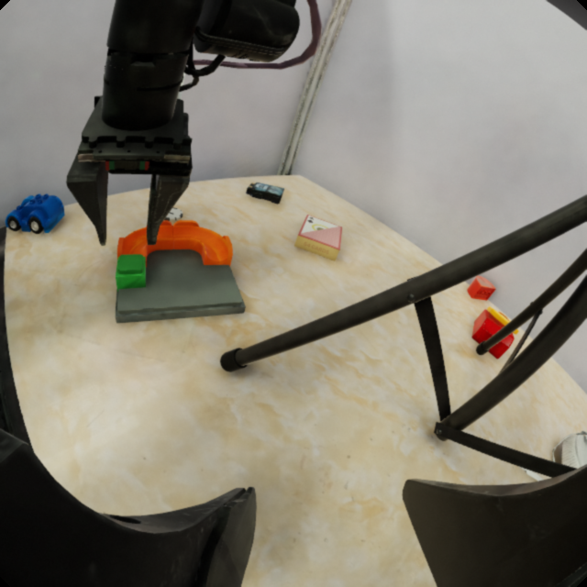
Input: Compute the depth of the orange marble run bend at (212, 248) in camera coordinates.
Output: 32.0 centimeters
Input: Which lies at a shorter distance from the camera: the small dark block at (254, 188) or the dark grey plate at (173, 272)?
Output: the dark grey plate
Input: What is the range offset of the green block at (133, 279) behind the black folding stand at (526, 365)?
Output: 9.4 centimeters
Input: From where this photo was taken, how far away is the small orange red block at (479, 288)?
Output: 46.9 centimeters
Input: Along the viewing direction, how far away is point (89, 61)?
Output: 24.7 centimeters
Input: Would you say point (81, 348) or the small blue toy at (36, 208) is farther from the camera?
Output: the small blue toy at (36, 208)
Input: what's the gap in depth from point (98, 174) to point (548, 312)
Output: 26.9 centimeters
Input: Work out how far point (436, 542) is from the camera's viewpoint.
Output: 6.4 centimeters
